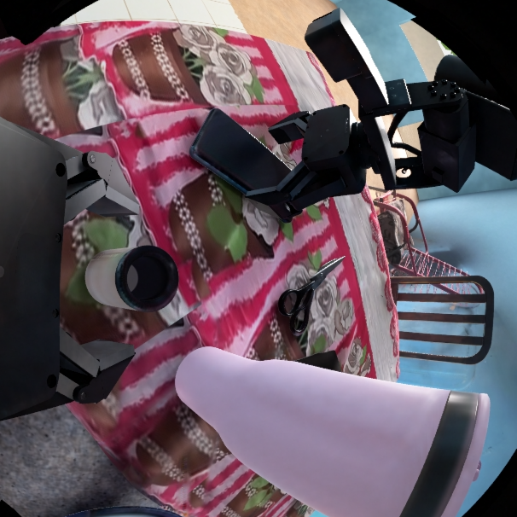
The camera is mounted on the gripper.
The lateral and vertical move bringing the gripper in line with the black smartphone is 65 mm right and 148 mm up.
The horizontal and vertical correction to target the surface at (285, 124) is 116 mm right and 184 mm up.
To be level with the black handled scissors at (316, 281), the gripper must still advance 231 mm.
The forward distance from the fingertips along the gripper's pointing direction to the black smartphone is 122 mm.
